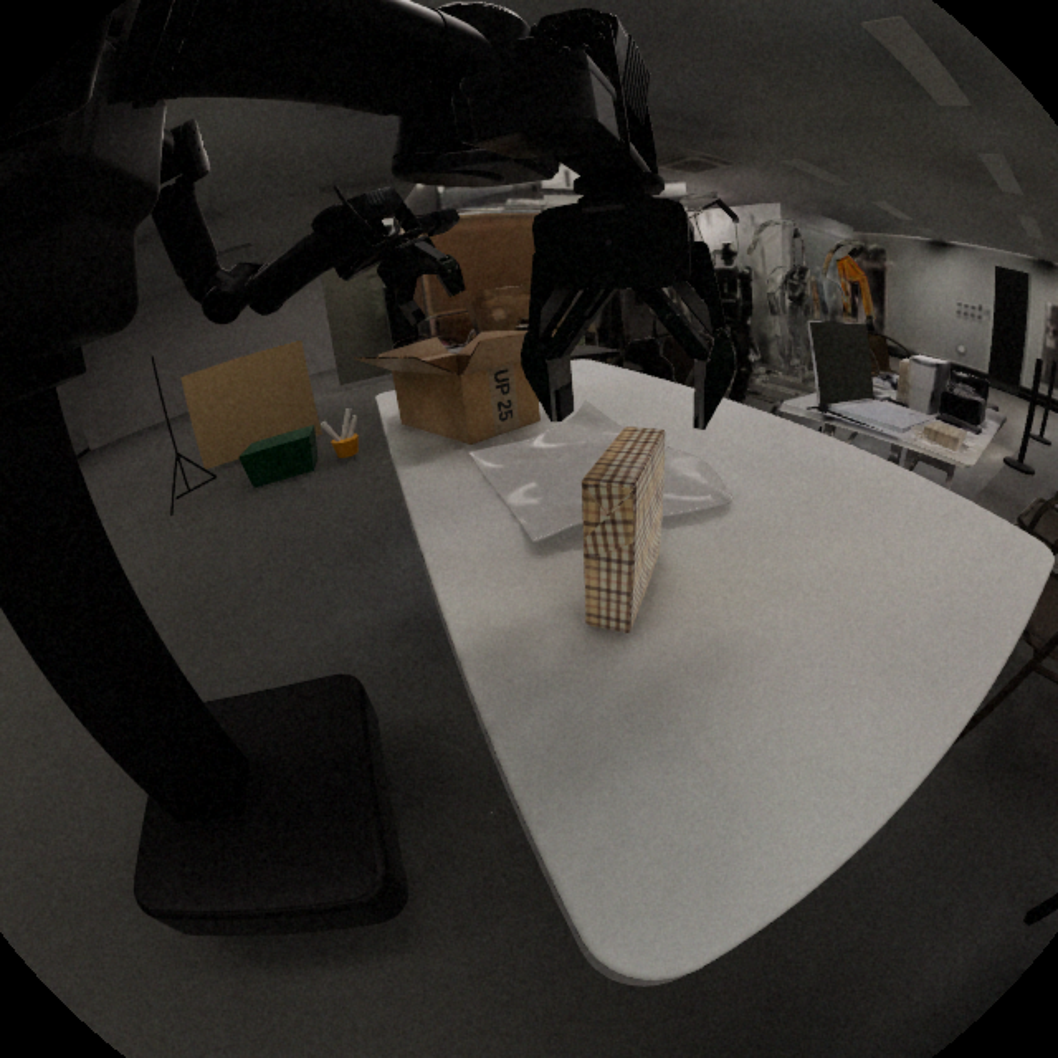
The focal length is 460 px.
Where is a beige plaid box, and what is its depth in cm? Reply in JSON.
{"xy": [630, 488], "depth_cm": 23.0}
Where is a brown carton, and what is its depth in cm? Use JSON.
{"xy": [498, 394], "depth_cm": 63.1}
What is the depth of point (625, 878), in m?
0.147
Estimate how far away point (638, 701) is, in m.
0.231
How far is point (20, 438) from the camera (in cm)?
29.9
